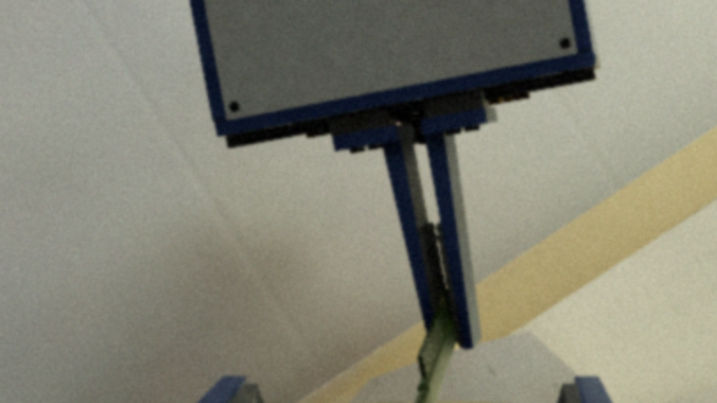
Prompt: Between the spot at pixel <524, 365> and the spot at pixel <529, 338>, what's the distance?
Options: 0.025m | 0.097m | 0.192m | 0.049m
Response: 0.025m

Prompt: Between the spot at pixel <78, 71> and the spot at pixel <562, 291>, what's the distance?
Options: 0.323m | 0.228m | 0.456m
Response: 0.456m

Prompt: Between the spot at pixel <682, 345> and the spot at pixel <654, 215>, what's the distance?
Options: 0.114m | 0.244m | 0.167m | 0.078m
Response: 0.114m

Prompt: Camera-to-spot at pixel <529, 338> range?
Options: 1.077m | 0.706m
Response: 1.077m

